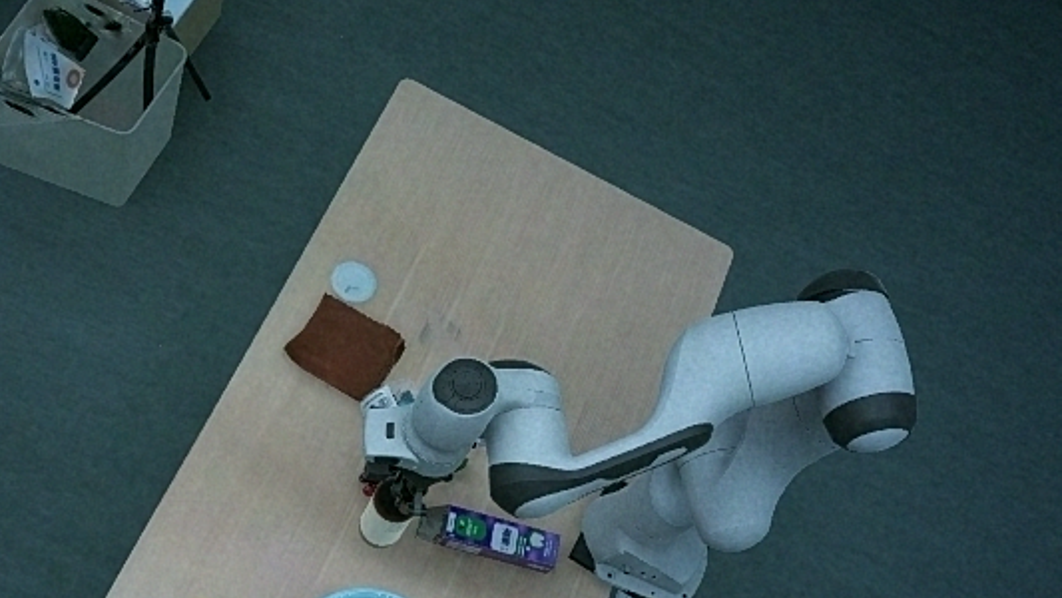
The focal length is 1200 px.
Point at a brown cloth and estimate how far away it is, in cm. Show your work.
Position in the image: (335, 331)
Endpoints: (306, 324), (388, 372)
Apparent span = sqrt((388 - 306)^2 + (372 - 324)^2) = 95 px
Actual span: about 15.5 cm
Distance = focal length * actual span / apparent span = 1200 * 15.5 / 95 = 195.8 cm
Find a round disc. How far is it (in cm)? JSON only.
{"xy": [351, 280], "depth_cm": 203.8}
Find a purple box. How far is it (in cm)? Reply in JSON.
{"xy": [532, 543], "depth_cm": 191.0}
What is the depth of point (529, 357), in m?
2.080
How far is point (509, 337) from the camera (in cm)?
208.4
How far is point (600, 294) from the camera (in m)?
2.168
